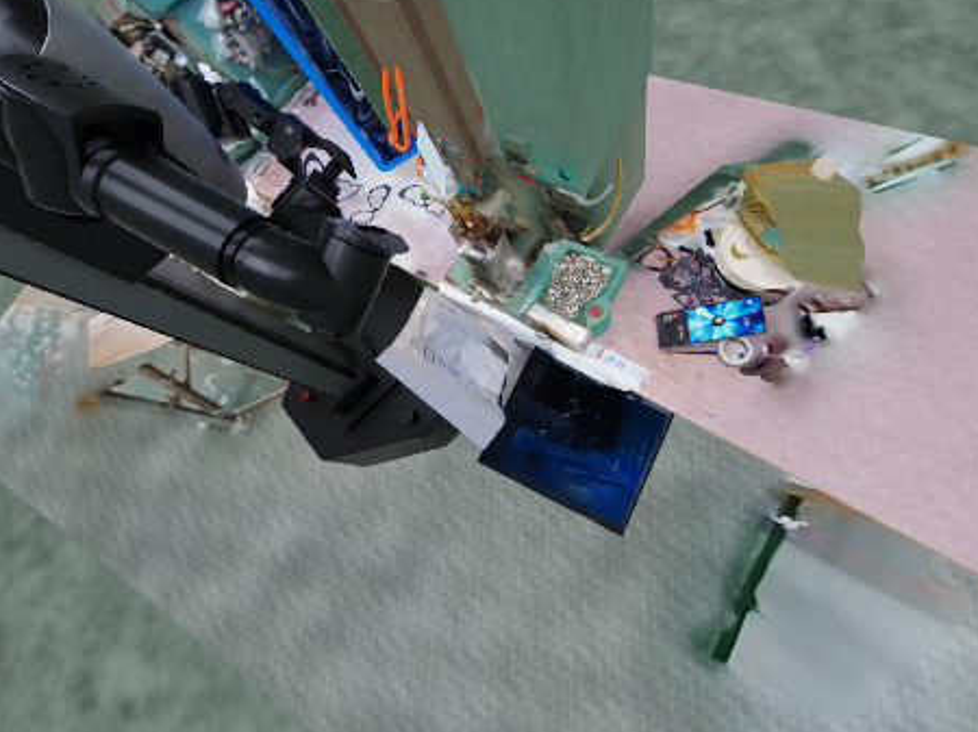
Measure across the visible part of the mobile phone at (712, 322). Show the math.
True size ≈ 19.7 cm
Opposite edges: (656, 331), (764, 314)
Size in pixels = sqrt((764 - 656)^2 + (331 - 314)^2) = 109 px
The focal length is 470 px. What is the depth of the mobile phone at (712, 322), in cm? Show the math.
Depth = focal length * true size / size in pixels = 470 * 19.7 / 109 = 84.9 cm
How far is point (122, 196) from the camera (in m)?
0.461
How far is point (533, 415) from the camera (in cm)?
152.9
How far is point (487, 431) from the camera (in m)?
1.331
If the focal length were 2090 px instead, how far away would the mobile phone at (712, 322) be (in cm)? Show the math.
Depth = focal length * true size / size in pixels = 2090 * 19.7 / 109 = 377.7 cm
